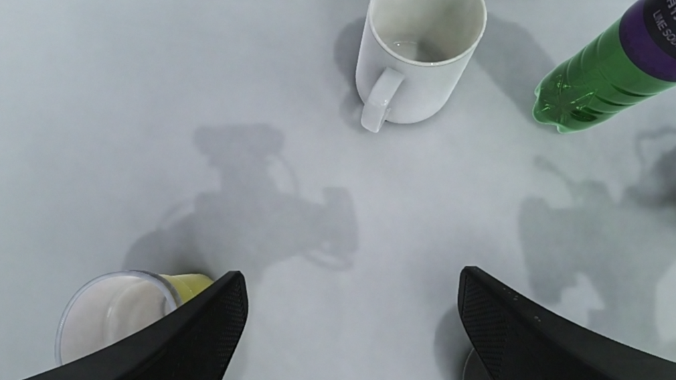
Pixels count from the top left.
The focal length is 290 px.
Not the pixel distance, the real one: how far is point (299, 195) from the white mug located at (408, 42)?
~187 mm
In three-dimensional space, how far apart are point (536, 7) and point (208, 82)?
About 350 mm, straight-line.
How far does the camera sit from point (208, 82)?
Estimated at 293 mm.
Estimate depth: the white mug located at (408, 42).
Approximately 287 mm.
If I'm looking through this camera, how far away is point (251, 150)?
Its depth is about 279 mm.
At what distance from the camera does point (6, 377) appear?
About 249 mm from the camera.
Camera-to-point (536, 7) range?
Somewhere near 299 mm.
